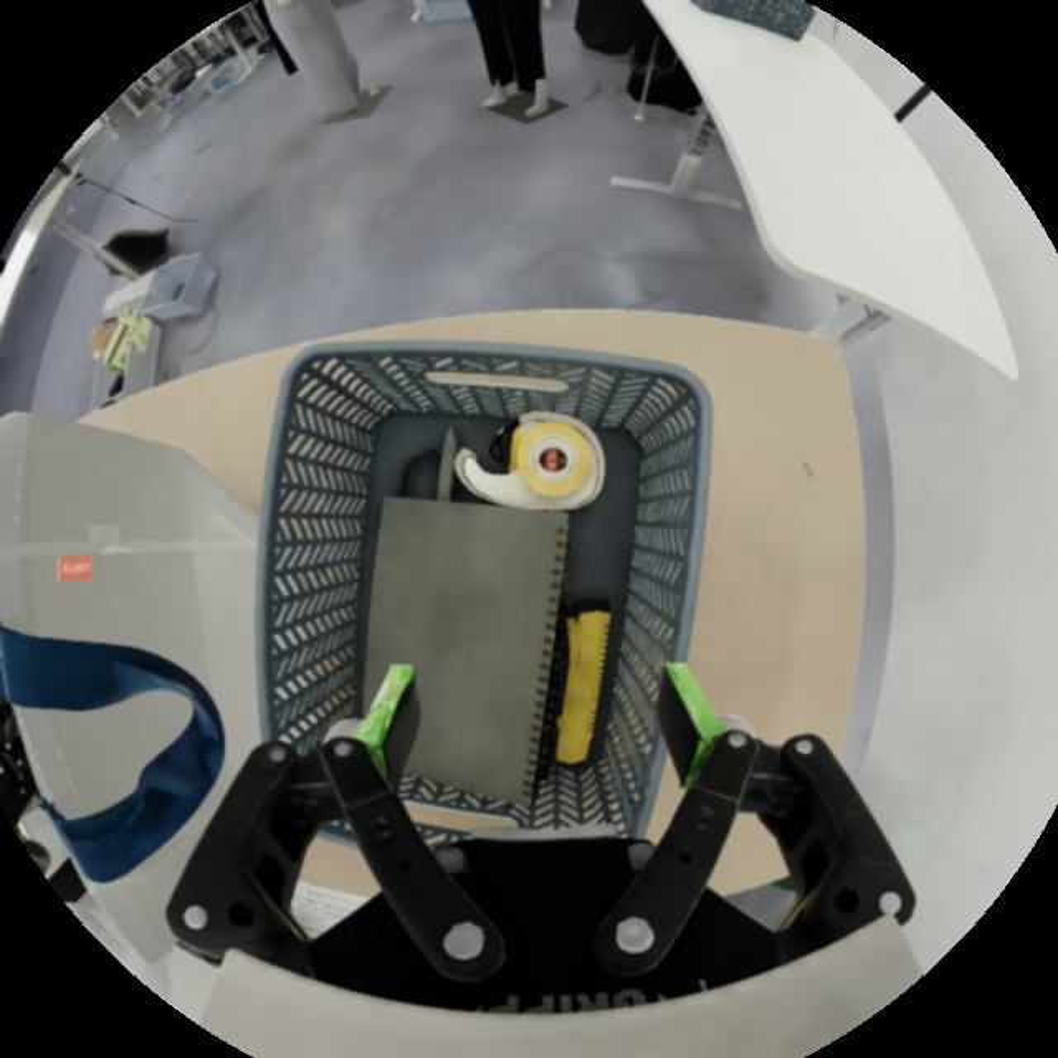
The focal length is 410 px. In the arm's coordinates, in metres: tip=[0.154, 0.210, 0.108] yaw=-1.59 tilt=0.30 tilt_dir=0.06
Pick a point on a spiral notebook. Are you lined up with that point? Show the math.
Spiral notebook: at (457, 594)
Spot straight below the gripper: (539, 613)
Gap right in the picture ≈ -0.056 m
Gap up in the picture ≈ 0.010 m
Picture right, in the arm's axes = (cos(yaw), sin(yaw)) = (cos(-1.59), sin(-1.59)) = (-0.019, -1.000)
Picture up, in the arm's axes = (-sin(yaw), cos(yaw)) = (1.000, -0.019)
Move = gap right · picture right + gap up · picture up = -0.056 · (-0.019, -1.000) + 0.010 · (1.000, -0.019) = (0.011, 0.056) m
Goal = tip + move = (0.154, 0.210) + (0.011, 0.056) = (0.165, 0.266) m
Distance to move = √(0.011² + 0.056²) = 0.057 m
Lined up (within 0.02 m)? 0.057 ≥ 0.02, so no
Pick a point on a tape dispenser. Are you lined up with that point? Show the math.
Tape dispenser: at (577, 448)
Spot straight below the gripper: (539, 613)
Gap right in the picture ≈ 0.025 m
Gap up in the picture ≈ 0.105 m
Picture right, in the arm's axes = (cos(yaw), sin(yaw)) = (cos(-1.59), sin(-1.59)) = (-0.019, -1.000)
Picture up, in the arm's axes = (-sin(yaw), cos(yaw)) = (1.000, -0.019)
Move = gap right · picture right + gap up · picture up = 0.025 · (-0.019, -1.000) + 0.105 · (1.000, -0.019) = (0.105, -0.027) m
Goal = tip + move = (0.154, 0.210) + (0.105, -0.027) = (0.259, 0.183) m
Distance to move = √(0.105² + (-0.027)²) = 0.108 m
Lined up (within 0.02 m)? 0.108 ≥ 0.02, so no
